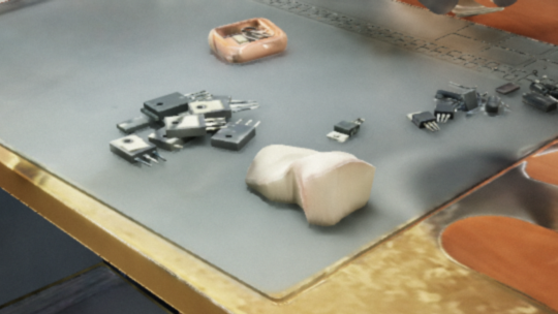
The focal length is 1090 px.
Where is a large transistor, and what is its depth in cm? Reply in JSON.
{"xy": [213, 107], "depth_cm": 57.4}
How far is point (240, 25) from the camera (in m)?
0.678
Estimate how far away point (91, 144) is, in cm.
56.9
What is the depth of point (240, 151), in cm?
55.3
